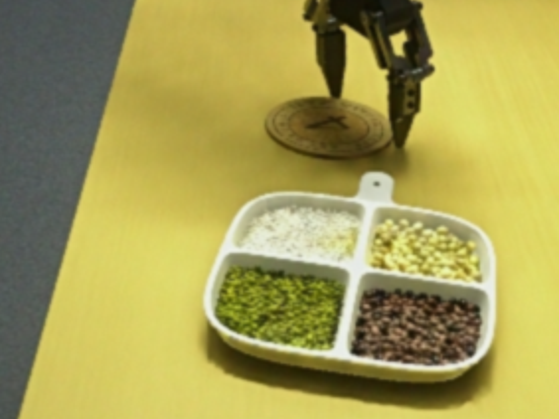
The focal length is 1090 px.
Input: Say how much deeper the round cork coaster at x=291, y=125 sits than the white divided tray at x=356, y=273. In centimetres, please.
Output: 19.5 cm
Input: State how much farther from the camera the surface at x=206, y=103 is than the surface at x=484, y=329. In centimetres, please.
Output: 25.8 cm
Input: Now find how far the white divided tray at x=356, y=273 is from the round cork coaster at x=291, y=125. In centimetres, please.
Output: 22.3 cm
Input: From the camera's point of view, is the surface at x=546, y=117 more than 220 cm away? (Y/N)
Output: N
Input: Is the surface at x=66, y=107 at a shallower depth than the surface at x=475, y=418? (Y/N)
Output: N
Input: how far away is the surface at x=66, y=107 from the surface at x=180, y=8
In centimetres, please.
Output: 152.3 cm
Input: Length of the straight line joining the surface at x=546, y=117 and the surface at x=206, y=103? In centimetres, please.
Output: 28.0 cm
